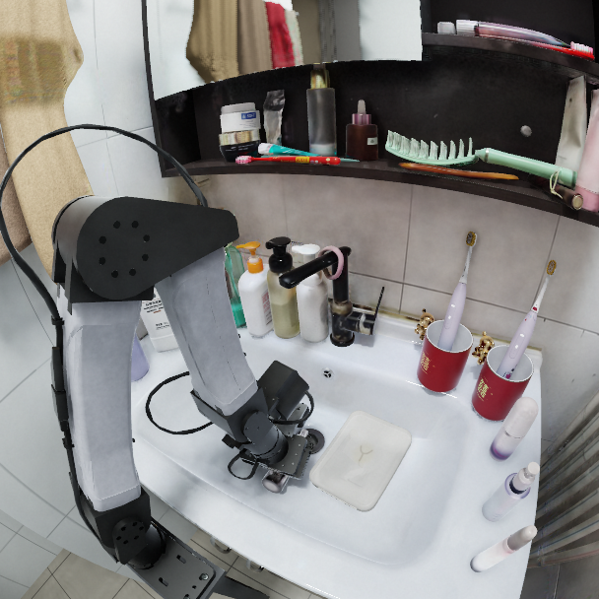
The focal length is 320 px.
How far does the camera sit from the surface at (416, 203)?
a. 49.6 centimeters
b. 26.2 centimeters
a
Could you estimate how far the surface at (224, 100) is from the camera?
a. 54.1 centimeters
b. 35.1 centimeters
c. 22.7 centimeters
a
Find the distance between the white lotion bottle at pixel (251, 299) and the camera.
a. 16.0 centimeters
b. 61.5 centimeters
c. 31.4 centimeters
b
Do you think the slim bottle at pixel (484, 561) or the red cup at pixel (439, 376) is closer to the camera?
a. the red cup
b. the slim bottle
b
